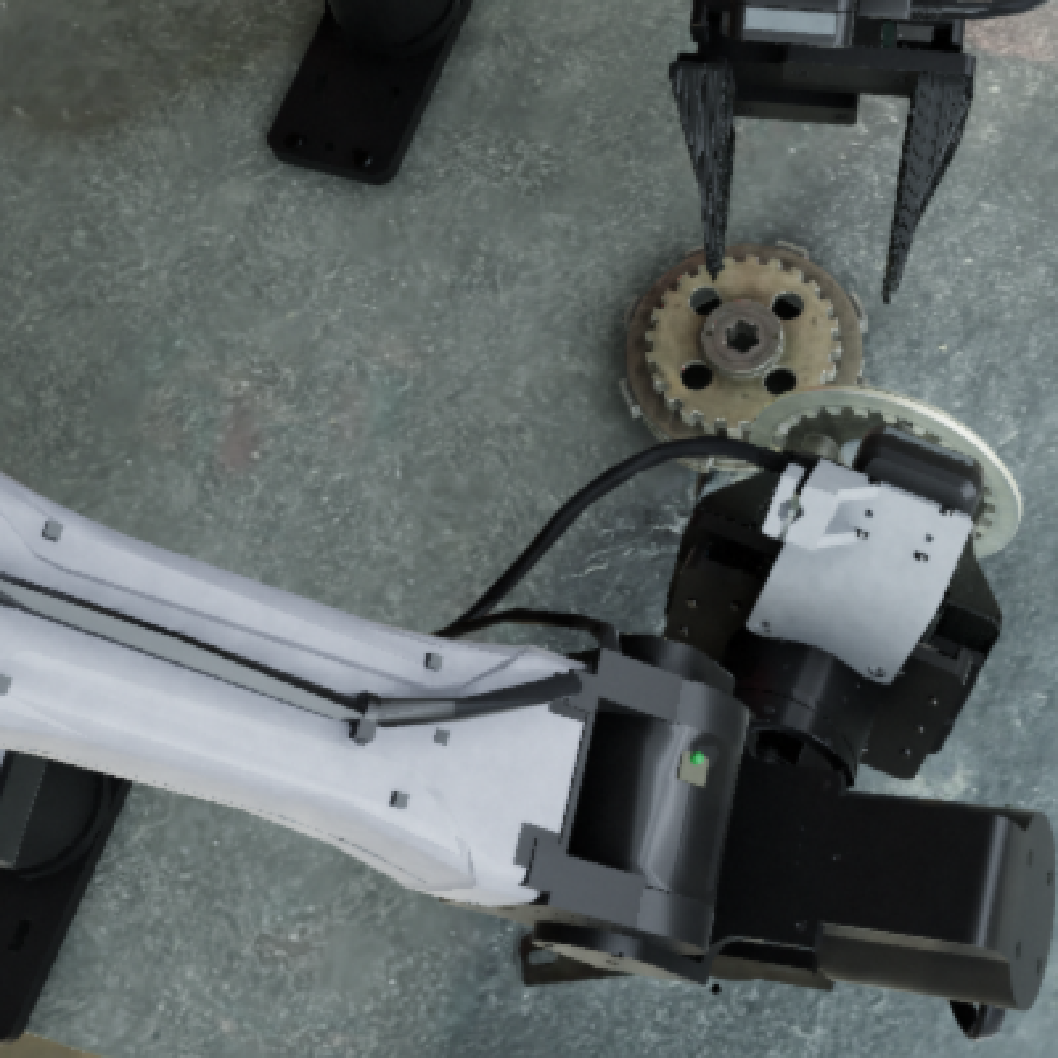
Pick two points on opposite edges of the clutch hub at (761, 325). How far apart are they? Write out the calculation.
Actual span ≈ 8.9 cm
Edges: (656, 390), (819, 290)
Span in pixels = sqrt((819 - 656)^2 + (390 - 290)^2) = 191 px
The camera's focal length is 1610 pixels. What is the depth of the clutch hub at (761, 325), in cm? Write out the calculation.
Distance from the camera = focal length * actual span / span in pixels = 1610 * 8.9 / 191 = 75.0 cm
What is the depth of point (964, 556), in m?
0.59
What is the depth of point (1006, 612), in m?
0.72
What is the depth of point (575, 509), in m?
0.54
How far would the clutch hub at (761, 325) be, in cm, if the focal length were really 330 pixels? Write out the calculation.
Distance from the camera = focal length * actual span / span in pixels = 330 * 8.9 / 191 = 15.4 cm
